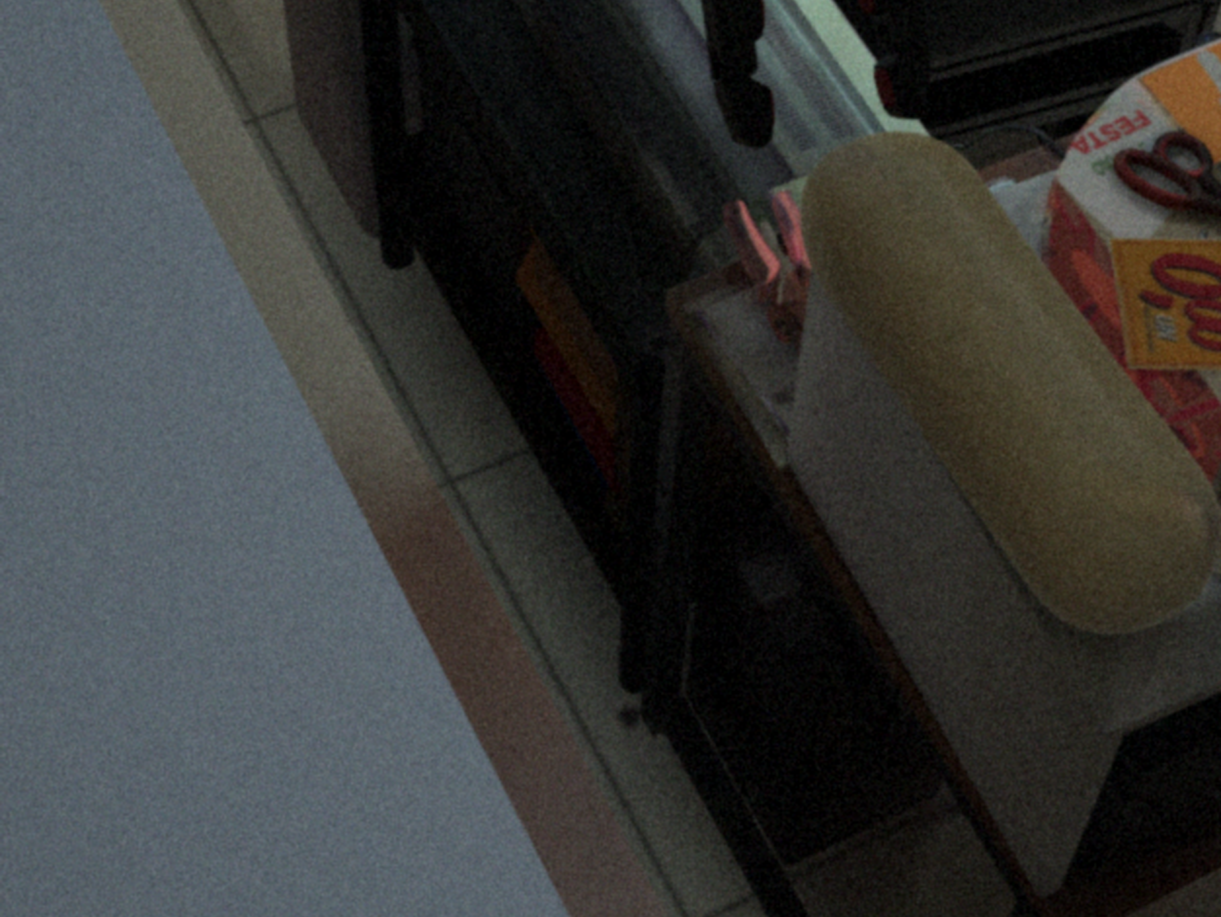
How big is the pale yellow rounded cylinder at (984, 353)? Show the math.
Physical size ≈ 38.9 cm
Endpoints: (832, 150), (1178, 612)
Size in the image = √((1178 − 832)² + (612 − 150)²) = 577 px
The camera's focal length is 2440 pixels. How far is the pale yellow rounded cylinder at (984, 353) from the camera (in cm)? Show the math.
Depth = focal length × physical size ÷ size in the image = 2440 × 38.9 ÷ 577 = 164.5 cm
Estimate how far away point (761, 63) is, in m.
2.273
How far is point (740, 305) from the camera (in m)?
2.029
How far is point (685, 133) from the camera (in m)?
2.276
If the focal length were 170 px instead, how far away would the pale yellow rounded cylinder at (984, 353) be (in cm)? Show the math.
Depth = focal length × physical size ÷ size in the image = 170 × 38.9 ÷ 577 = 11.5 cm
